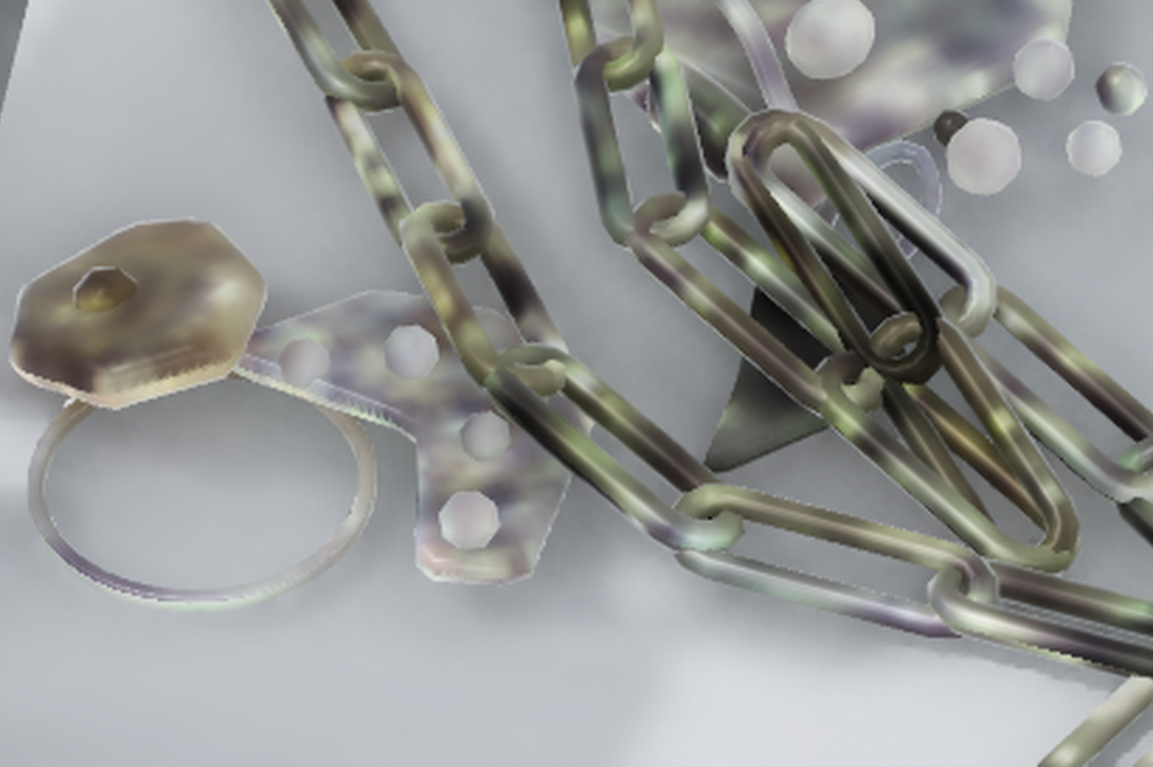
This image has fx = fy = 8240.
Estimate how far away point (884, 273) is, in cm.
53.7
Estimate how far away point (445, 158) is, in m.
0.552
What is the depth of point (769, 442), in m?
0.535
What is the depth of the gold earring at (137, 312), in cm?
53.3
